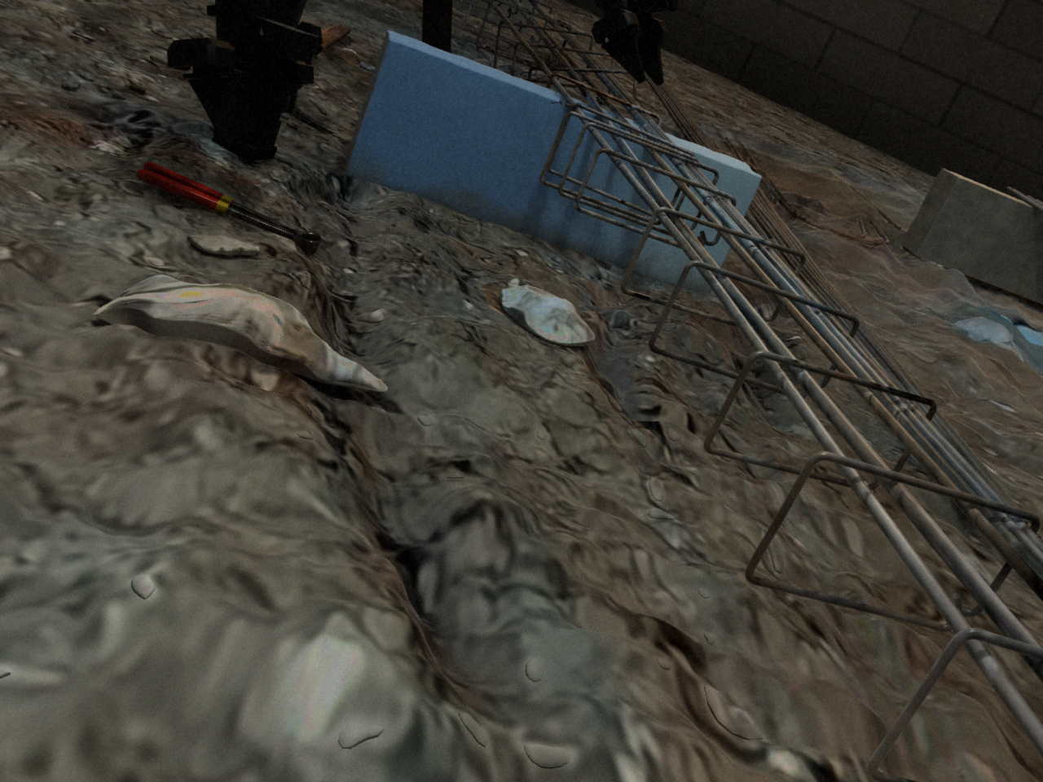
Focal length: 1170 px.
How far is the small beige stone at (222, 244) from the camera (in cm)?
122.0
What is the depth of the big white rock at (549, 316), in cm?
144.5
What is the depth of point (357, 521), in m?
0.904
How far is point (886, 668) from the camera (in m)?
1.032
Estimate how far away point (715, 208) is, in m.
1.425
